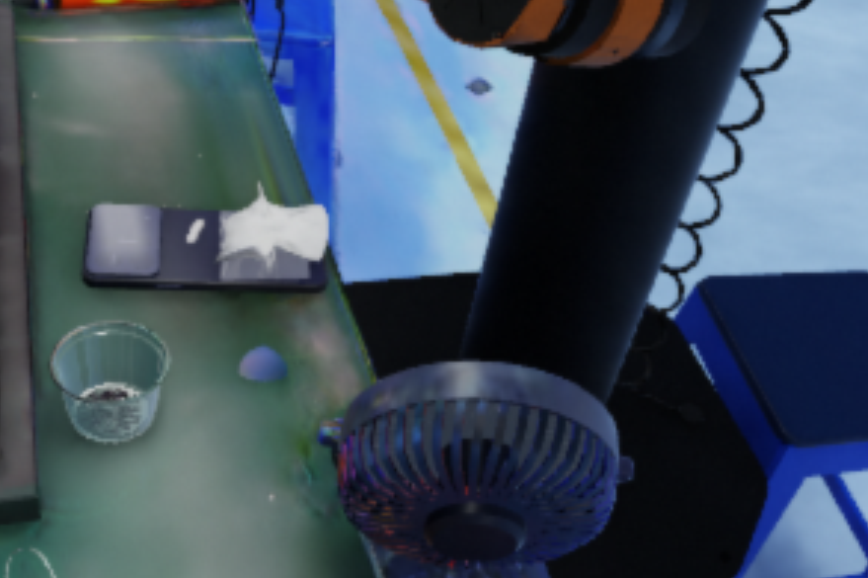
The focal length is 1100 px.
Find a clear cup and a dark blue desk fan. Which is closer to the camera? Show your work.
Clear cup: pixel (108, 348), depth ≈ 67.1 cm
Dark blue desk fan: pixel (454, 460), depth ≈ 51.8 cm
Depths: 51.8 < 67.1
Closer to the camera: dark blue desk fan
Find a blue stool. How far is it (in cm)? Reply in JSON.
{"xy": [830, 357], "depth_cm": 133.5}
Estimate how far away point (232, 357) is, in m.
0.726
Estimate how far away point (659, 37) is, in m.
0.498
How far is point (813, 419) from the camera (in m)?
1.251
